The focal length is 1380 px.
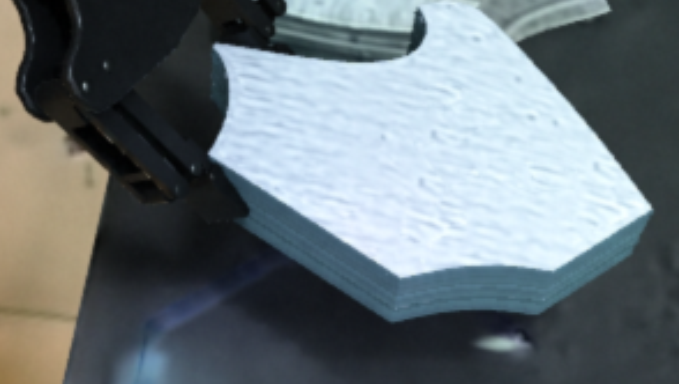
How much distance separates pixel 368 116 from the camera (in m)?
0.437

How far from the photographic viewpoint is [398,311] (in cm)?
42.2

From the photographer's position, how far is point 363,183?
0.423m

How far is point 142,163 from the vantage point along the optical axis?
1.322 feet

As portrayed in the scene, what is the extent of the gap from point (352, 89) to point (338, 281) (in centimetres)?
6.2

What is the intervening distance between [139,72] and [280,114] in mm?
54

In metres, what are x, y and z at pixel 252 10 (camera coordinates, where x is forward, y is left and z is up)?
(0.445, 0.028, 0.058)

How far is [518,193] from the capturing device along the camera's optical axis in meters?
0.425

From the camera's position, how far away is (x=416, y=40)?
473 mm

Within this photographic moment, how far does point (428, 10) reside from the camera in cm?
46.3

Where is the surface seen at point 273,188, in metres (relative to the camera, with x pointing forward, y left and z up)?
(0.420, 0.020, 0.001)

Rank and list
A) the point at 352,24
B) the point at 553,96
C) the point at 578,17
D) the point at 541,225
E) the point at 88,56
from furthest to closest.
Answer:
1. the point at 578,17
2. the point at 352,24
3. the point at 553,96
4. the point at 541,225
5. the point at 88,56

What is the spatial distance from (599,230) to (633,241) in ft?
0.080

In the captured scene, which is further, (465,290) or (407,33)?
(407,33)

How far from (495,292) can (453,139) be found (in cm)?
5.0

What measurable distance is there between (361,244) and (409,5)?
0.169 meters

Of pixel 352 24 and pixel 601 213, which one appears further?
pixel 352 24

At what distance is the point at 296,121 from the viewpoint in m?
0.434

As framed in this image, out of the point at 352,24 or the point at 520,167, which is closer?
the point at 520,167

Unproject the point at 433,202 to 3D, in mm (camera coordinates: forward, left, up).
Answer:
(421, -29, -3)

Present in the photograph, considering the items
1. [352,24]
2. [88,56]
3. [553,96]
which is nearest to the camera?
[88,56]

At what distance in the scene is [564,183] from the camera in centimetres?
42.8

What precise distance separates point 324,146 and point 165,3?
6.5cm
